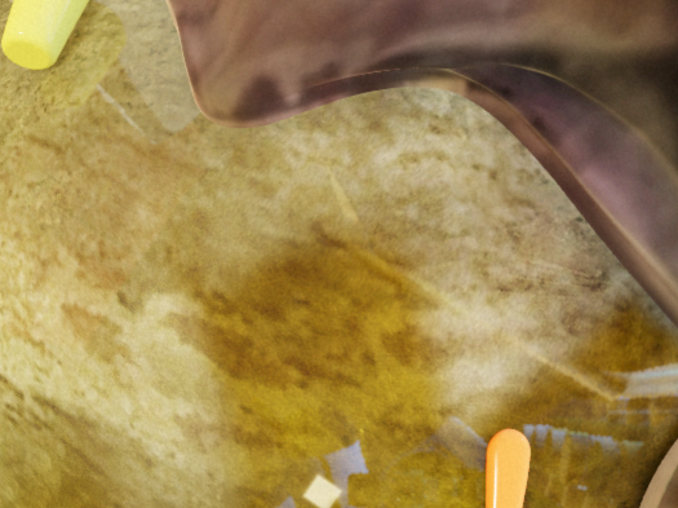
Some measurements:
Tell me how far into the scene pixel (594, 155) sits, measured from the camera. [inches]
8.9
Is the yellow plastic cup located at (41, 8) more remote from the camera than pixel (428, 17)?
yes
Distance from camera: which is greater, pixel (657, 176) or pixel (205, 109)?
pixel (205, 109)
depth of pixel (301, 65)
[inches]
9.6
